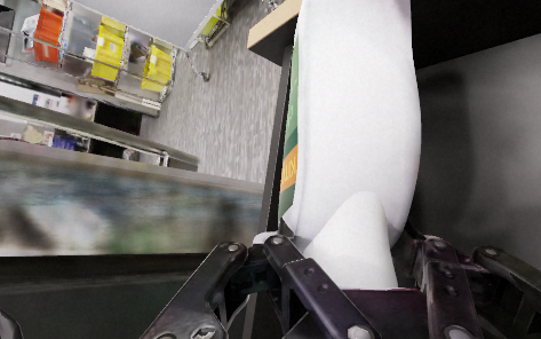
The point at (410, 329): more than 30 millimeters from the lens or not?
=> yep
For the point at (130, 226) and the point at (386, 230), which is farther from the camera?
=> the point at (130, 226)
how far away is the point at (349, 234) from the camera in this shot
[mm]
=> 113 millimeters
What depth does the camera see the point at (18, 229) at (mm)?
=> 185 millimeters
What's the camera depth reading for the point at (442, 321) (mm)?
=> 67 millimeters
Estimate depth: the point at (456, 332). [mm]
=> 63 millimeters
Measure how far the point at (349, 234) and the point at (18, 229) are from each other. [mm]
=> 210 millimeters
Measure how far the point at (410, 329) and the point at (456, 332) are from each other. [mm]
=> 13 millimeters
